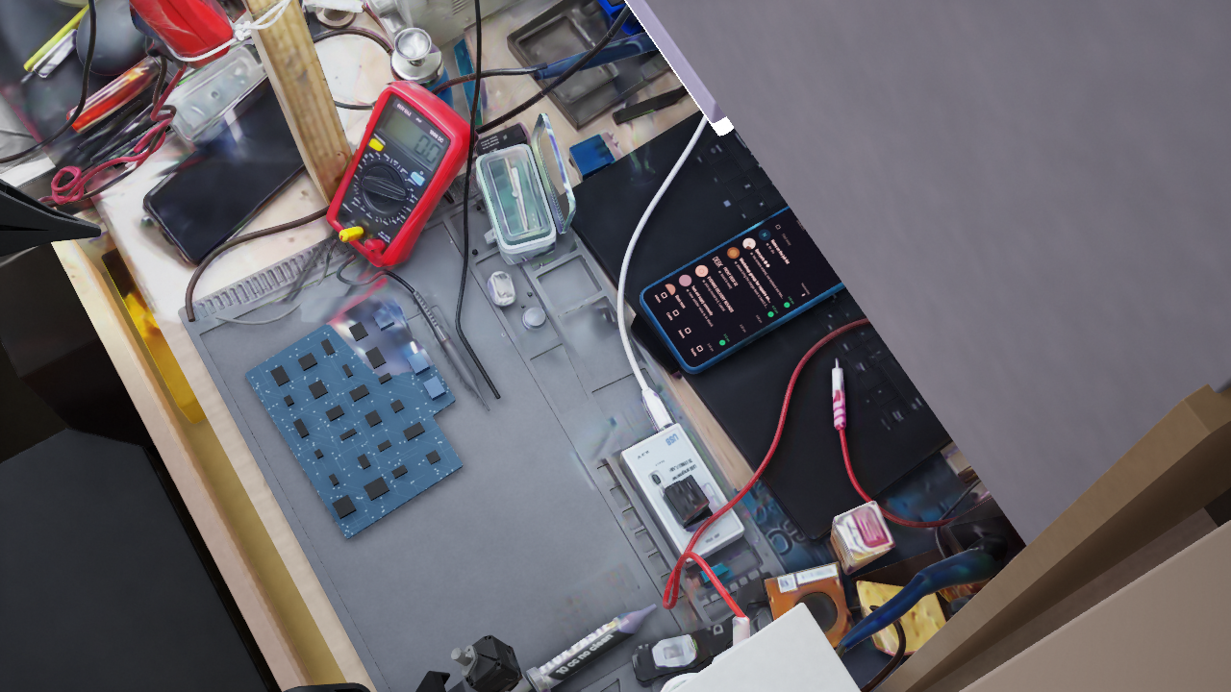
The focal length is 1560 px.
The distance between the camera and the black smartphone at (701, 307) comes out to 119.6 cm.
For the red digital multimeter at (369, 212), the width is 7.6 cm.
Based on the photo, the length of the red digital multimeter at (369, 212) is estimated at 13.1 cm.
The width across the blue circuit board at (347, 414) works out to 12.4 cm.
